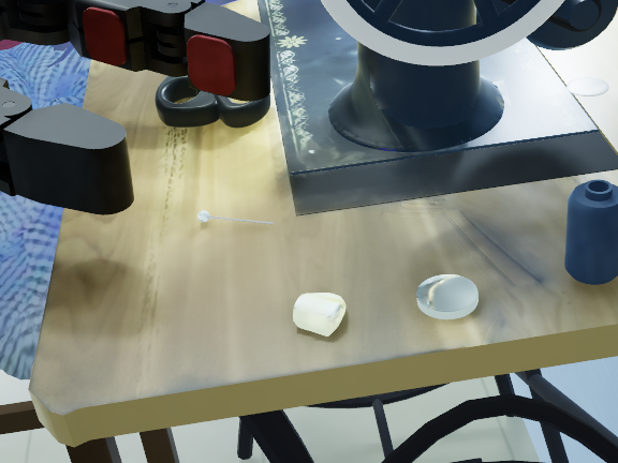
From the lens, the sewing machine hand wheel at (462,45) is about 48.4 cm away.
From the lens, the spot at (393,95) is about 56.9 cm away.
From the lens, the spot at (514,137) is about 57.0 cm away.
From the lens, the spot at (227,91) is about 56.3 cm away.
From the lens, the spot at (0,79) is about 50.3 cm away.
